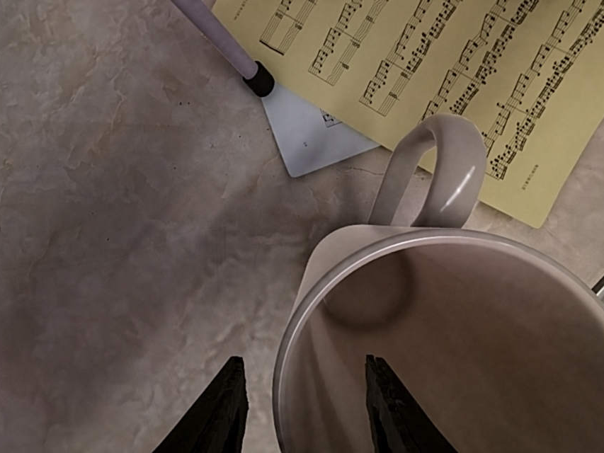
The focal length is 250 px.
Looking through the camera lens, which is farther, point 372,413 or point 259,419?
point 259,419

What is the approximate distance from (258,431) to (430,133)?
25.2 cm

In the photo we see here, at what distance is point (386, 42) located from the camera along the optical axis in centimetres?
19.1

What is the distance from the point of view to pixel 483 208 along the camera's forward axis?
19.1 centimetres

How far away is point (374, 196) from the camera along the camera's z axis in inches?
7.75

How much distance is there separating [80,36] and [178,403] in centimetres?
32.4

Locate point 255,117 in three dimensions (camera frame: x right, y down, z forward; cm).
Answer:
(-3.7, -9.0, 20.2)

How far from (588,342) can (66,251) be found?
12.60 inches

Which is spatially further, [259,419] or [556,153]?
[259,419]

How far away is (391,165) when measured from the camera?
0.136m

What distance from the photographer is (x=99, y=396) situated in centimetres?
21.7

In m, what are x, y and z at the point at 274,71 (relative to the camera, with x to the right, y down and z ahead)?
(-0.022, -0.123, 0.197)

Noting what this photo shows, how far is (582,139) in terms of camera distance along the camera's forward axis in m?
0.178

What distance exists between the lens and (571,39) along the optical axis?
180 millimetres

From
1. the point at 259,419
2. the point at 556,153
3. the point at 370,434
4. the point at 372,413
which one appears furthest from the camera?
the point at 259,419

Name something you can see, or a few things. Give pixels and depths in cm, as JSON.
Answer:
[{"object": "pale lilac music stand", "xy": [218, 35], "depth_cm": 15.0}]

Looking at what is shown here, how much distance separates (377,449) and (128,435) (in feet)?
0.823

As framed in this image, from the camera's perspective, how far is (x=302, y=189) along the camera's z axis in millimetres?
201
